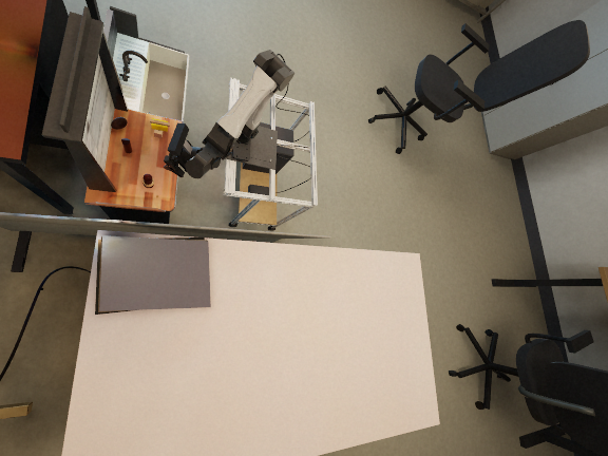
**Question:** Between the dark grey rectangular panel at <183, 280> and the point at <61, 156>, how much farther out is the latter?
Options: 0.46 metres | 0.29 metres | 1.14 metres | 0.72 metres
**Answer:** 0.46 metres

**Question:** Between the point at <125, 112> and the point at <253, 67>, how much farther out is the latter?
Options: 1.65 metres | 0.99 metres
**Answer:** 0.99 metres

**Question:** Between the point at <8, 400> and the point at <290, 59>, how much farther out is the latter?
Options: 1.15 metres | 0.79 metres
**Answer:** 1.15 metres

